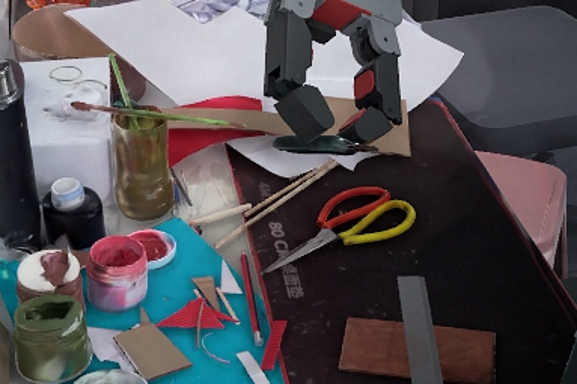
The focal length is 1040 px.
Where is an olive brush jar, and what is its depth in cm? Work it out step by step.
Position in the image: (136, 179)
Edge pixels: (116, 168), (168, 166)
Span in pixels = sqrt((168 - 116)^2 + (168 - 166)^2) = 52 px
Actual span: about 5.9 cm
Depth = focal length * actual span / span in pixels = 1040 * 5.9 / 52 = 118.0 cm
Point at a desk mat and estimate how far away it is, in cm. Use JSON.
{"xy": [464, 199], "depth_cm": 119.3}
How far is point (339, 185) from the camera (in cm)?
123.4
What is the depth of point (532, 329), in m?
0.99
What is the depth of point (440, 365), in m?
0.94
